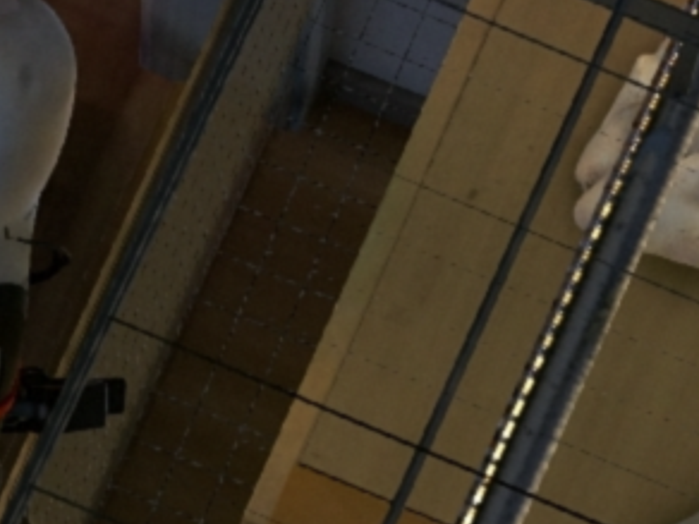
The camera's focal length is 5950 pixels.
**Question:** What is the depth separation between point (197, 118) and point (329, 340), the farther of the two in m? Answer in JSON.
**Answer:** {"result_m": 0.98}

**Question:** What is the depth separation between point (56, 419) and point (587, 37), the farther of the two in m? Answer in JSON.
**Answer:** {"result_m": 1.09}

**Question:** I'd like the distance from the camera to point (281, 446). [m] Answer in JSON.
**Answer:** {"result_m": 3.30}

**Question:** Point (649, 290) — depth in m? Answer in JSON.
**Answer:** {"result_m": 3.34}

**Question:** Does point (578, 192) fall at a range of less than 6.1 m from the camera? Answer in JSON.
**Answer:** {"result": true}

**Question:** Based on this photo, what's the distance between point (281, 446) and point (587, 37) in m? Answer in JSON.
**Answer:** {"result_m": 0.30}

